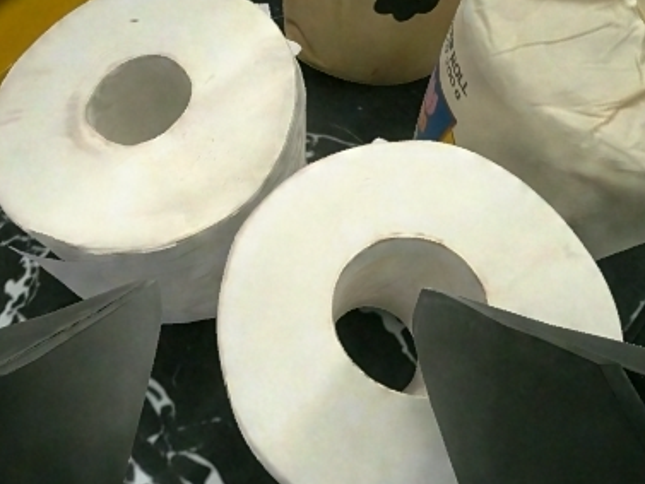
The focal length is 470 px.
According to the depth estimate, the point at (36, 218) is 5.4 in from the camera.
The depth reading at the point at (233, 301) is 5.2 in.
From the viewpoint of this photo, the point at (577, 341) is 2.7 in away.
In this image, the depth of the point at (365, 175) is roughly 5.7 in.
